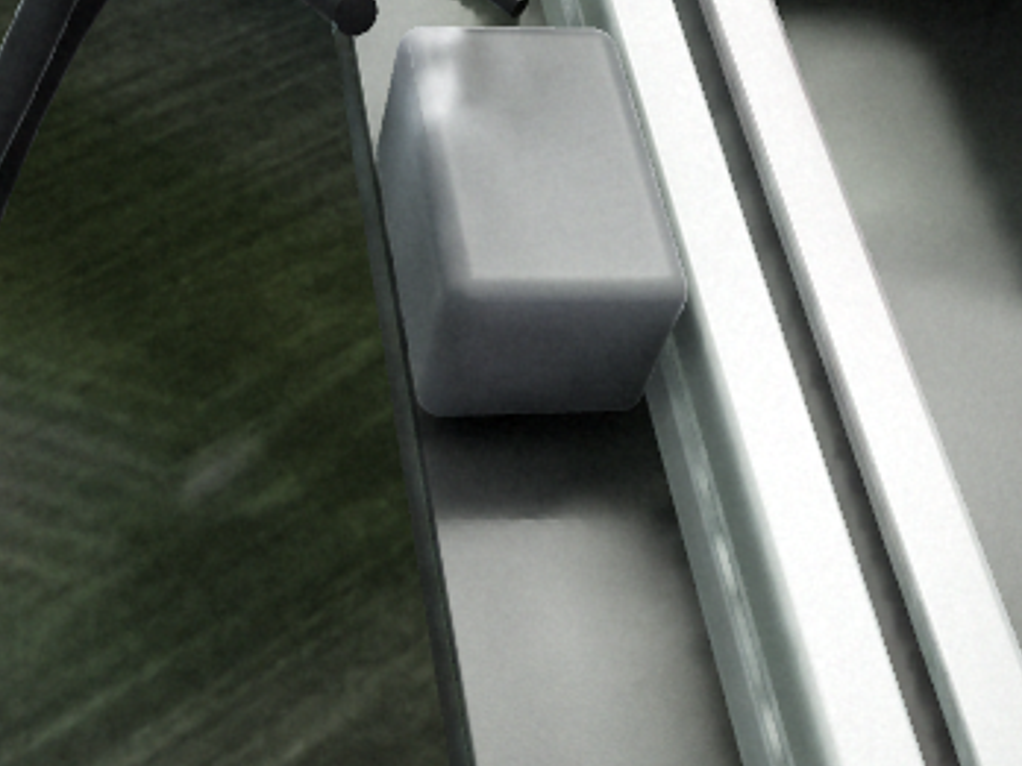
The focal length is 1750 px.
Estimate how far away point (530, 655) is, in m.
0.31
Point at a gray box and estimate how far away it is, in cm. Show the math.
Pixel: (582, 221)
Endpoints: (499, 26), (563, 413)
Size in the image = √((563 - 499)² + (413 - 26)²) = 392 px
Physical size ≈ 7.7 cm
Depth = focal length · physical size / size in the image = 1750 · 7.7 / 392 = 34.4 cm
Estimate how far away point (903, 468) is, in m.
0.30
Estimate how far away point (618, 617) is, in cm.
31.3
